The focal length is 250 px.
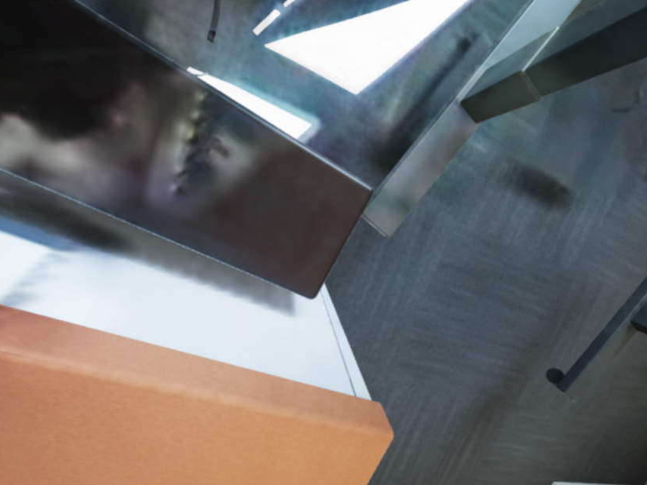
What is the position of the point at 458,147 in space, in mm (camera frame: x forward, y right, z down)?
(451, 261, -177)

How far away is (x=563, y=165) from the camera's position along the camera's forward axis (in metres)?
0.775

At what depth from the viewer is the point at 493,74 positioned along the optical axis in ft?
1.260

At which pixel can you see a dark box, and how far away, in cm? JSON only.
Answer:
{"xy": [151, 145], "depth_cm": 25.9}

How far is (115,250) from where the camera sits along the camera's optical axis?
30.7 cm

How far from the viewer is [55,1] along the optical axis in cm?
23.1

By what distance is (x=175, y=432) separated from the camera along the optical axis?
0.166 m

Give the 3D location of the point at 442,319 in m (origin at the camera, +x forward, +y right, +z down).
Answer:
(0.828, 0.426, 0.274)

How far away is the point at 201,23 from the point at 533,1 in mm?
666

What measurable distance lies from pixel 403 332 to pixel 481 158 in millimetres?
617

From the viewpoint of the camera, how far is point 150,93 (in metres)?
0.251

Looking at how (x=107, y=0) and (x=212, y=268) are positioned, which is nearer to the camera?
(x=212, y=268)

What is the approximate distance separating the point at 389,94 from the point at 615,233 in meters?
1.061

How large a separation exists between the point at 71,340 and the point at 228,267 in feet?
0.788

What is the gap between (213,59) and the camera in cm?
60.6

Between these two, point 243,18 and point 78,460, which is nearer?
point 78,460

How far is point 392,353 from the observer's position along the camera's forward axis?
0.827m

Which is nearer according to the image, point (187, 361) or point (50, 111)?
point (187, 361)
